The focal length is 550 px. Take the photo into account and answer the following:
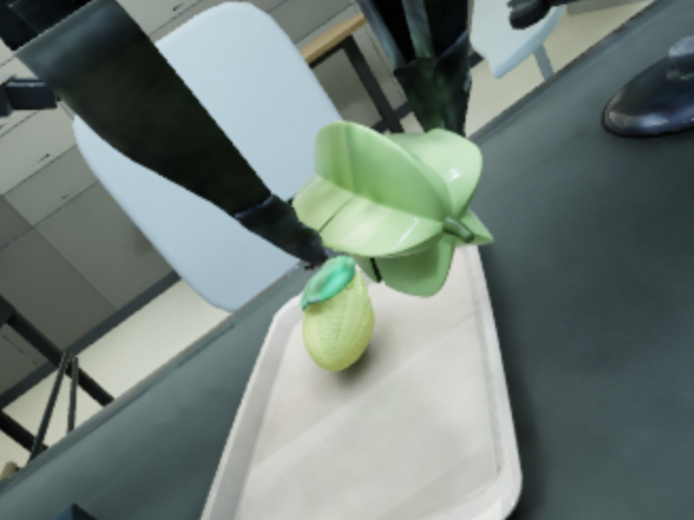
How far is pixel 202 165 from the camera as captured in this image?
12.1 centimetres

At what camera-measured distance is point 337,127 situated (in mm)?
157

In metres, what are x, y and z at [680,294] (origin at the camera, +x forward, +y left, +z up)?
(0.210, -0.133, -0.015)

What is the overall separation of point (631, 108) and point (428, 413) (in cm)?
23.5

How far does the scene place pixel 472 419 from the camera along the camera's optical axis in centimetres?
21.4

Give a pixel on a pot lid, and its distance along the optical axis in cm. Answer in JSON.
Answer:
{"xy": [680, 98], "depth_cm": 30.9}

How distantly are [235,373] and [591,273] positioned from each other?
0.23 meters

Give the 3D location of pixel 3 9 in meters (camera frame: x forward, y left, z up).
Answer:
(0.101, 0.059, 0.043)

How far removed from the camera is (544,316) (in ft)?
0.80

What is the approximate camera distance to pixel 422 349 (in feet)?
0.89

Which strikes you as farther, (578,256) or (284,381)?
(284,381)

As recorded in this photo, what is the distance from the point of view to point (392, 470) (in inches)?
8.51

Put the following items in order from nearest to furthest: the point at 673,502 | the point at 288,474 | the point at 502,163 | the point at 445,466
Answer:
the point at 673,502
the point at 445,466
the point at 288,474
the point at 502,163

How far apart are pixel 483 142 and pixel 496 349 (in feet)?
0.90

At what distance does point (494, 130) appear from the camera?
1.511 feet

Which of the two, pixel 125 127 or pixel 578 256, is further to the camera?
pixel 578 256

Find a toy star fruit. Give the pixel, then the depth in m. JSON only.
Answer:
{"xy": [411, 244], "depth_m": 0.134}

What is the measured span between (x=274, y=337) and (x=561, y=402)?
201mm

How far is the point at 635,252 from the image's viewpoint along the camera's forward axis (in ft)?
0.80
